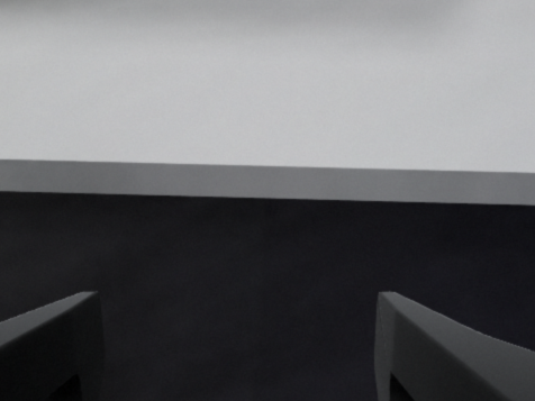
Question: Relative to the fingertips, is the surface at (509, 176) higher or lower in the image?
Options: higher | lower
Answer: higher

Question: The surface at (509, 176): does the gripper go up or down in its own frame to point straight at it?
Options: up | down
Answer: down

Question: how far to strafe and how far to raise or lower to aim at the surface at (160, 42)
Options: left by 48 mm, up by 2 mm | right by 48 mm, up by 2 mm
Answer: left by 48 mm, up by 2 mm

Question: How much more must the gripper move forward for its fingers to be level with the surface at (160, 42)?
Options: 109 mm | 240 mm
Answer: 240 mm

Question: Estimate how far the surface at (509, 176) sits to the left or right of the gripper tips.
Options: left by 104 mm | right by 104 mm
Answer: right by 104 mm

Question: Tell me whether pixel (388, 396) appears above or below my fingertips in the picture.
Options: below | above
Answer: below

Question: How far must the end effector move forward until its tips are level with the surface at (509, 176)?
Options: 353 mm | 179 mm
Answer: 179 mm

